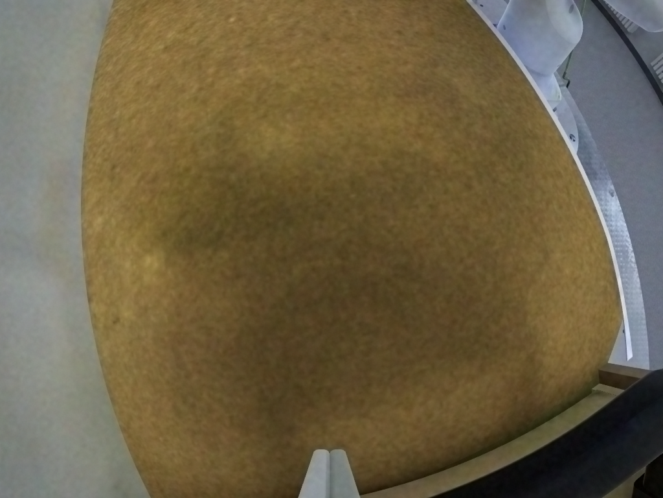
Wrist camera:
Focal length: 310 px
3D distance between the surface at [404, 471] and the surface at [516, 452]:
0.091 m.
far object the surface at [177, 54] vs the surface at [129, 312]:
The surface at [177, 54].
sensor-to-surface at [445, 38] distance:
0.262 m.
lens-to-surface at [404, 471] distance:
0.198 m.
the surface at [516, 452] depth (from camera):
0.174 m.
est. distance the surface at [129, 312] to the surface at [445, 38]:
0.401 m.
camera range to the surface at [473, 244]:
0.227 m.
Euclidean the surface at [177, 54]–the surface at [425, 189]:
0.290 m.
